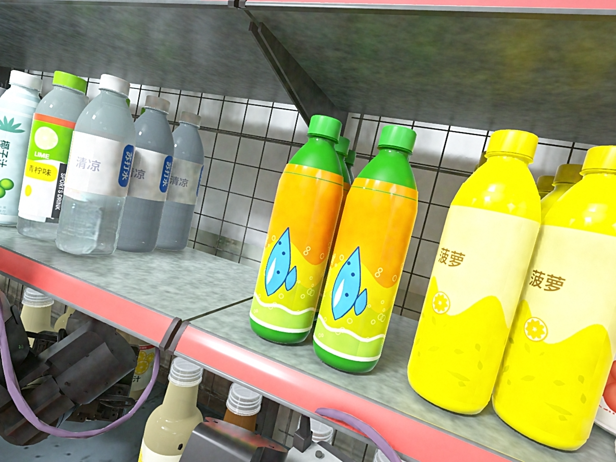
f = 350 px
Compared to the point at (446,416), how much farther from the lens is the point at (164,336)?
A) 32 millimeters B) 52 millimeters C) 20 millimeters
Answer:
B
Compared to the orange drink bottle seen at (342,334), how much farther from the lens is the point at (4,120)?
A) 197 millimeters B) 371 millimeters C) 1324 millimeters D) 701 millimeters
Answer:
A
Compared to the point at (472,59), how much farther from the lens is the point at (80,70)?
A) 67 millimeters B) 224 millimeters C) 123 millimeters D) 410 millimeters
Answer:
D
